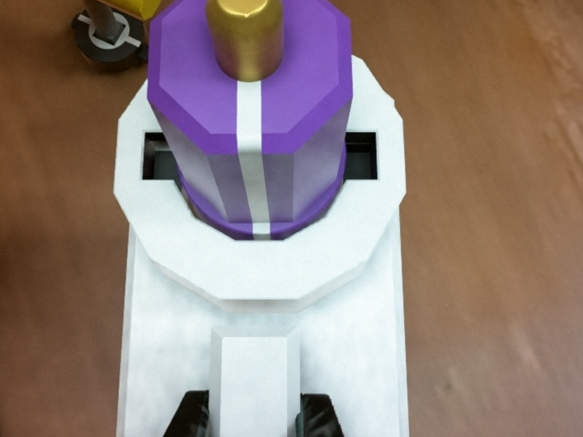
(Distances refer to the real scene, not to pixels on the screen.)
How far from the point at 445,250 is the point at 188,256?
0.646 ft

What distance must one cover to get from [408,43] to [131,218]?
22.9 cm

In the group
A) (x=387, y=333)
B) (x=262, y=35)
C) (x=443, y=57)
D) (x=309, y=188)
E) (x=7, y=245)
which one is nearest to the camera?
(x=262, y=35)

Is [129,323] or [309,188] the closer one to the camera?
[309,188]

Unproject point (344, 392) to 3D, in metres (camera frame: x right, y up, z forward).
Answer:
(0.010, -0.034, 0.133)

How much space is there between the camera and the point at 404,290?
0.961 feet

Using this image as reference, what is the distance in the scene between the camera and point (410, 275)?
294mm

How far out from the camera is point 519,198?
303 mm

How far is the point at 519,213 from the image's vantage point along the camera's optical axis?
301 mm

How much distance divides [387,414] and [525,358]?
0.576 ft

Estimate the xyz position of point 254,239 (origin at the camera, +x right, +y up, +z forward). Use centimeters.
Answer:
(-0.7, -0.4, 12.5)

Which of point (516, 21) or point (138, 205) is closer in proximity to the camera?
point (138, 205)

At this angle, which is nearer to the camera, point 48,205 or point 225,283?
point 225,283

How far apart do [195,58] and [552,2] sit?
286 mm

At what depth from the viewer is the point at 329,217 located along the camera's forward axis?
122 mm

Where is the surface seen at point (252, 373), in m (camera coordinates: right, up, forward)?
(-0.006, -0.024, 0.104)

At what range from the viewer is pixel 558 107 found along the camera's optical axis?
1.026ft

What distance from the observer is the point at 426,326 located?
29.0 cm

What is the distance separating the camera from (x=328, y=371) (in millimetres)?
134

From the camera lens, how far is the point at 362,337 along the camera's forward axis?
13.6 centimetres

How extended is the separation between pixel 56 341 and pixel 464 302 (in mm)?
174

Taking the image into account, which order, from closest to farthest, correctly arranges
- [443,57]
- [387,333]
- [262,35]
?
[262,35] → [387,333] → [443,57]
